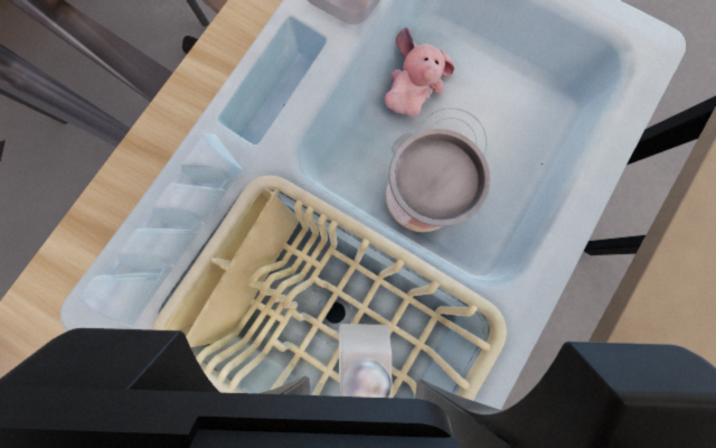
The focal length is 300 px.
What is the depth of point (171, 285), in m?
0.190
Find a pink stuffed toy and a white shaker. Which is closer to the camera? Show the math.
Pink stuffed toy: at (418, 70), depth ≈ 23.1 cm
White shaker: at (364, 357), depth ≈ 17.4 cm
Comparison: 17.4 < 23.1
Answer: white shaker
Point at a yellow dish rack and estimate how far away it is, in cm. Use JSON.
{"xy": [251, 255], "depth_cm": 19.8}
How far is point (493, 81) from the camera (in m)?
0.268
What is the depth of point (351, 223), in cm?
18.6
